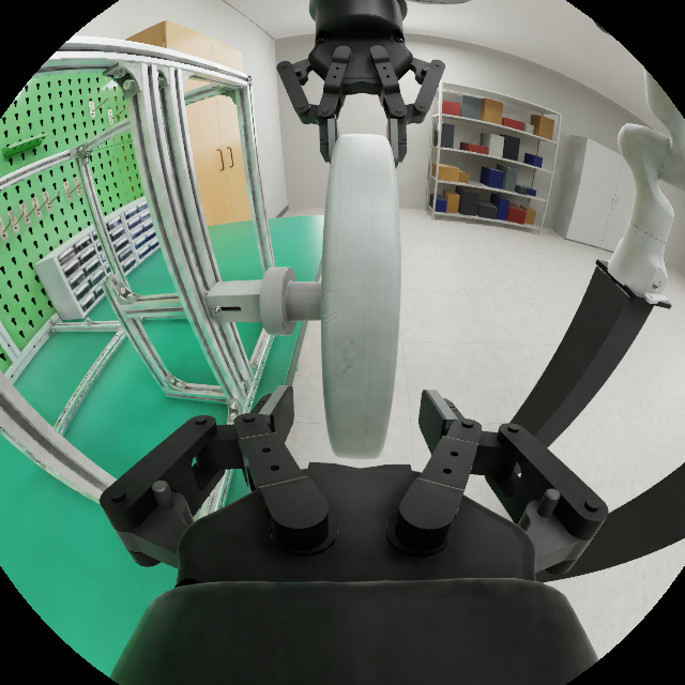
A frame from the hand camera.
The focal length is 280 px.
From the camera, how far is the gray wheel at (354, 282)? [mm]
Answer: ~119 millimeters
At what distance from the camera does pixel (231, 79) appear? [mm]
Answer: ~217 millimeters
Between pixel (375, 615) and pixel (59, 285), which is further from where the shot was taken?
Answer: Pixel (59, 285)
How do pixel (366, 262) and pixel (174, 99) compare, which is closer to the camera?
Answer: Pixel (366, 262)
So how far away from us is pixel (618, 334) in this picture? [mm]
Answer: ~458 millimeters
